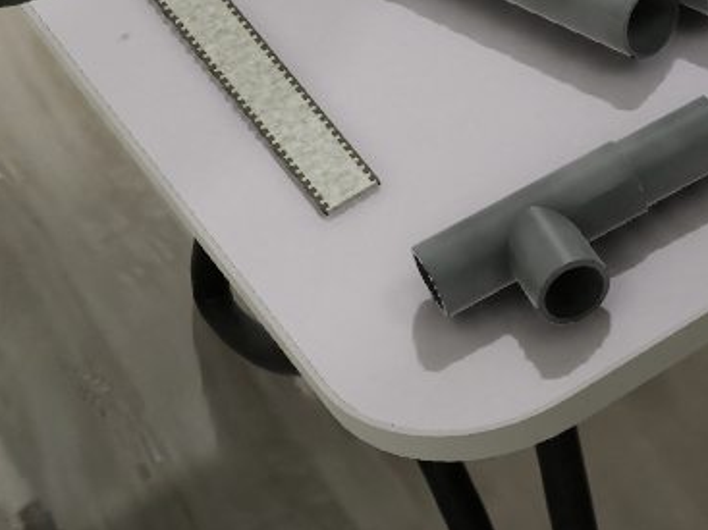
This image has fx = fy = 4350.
1. What's the range from the camera to pixel 226,4?
[a] 1.0 m [b] 1.5 m [c] 2.3 m
[b]
2. how far pixel 633,83 from pixel 417,232
[a] 0.2 m [b] 0.1 m
[b]
3. So how far away from us is pixel 417,232 in this picture?
[a] 2.1 m [b] 3.2 m [c] 1.4 m [d] 4.9 m
[c]
4. distance from pixel 593,218 to pixel 226,4?
[a] 0.2 m [b] 0.3 m
[a]
5. What is the depth value of pixel 319,280?
[a] 1.4 m [b] 0.8 m
[a]
6. distance from camera to pixel 593,218?
[a] 1.4 m [b] 2.1 m
[a]
7. camera to pixel 633,83 distance pls
[a] 2.4 m [b] 1.4 m
[b]
